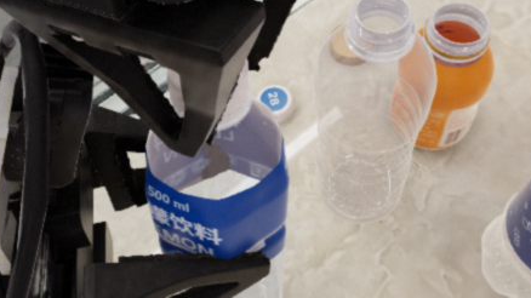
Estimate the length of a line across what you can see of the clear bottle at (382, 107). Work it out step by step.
Real span ≈ 5.9 cm
Opposite edges: (313, 107), (430, 107)
Span in pixels = 430 − 313 = 117 px
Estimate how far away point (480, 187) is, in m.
0.382
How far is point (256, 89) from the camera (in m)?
0.450
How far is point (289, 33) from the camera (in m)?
0.481
